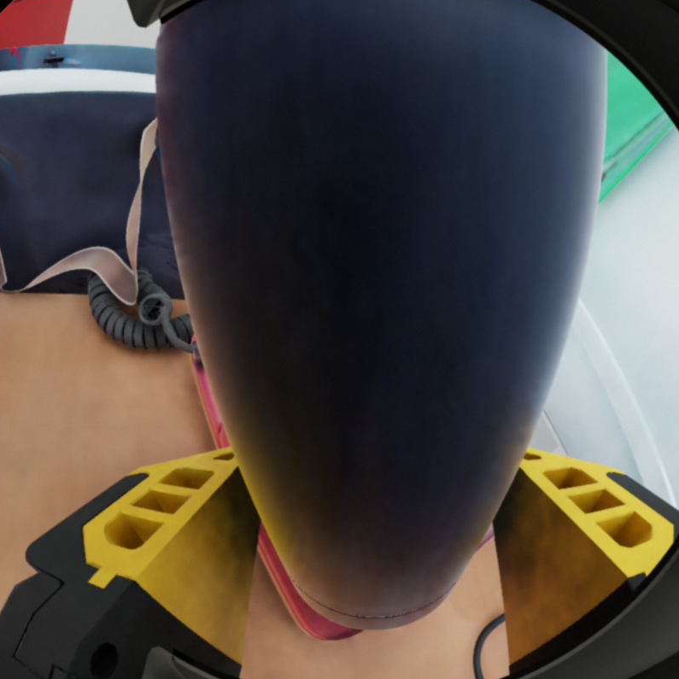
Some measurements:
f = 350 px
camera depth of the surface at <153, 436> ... 0.152 meters
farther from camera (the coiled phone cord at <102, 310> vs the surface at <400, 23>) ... The coiled phone cord at <102, 310>
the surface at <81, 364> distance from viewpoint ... 0.152 meters
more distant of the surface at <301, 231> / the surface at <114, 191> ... The surface at <114, 191>
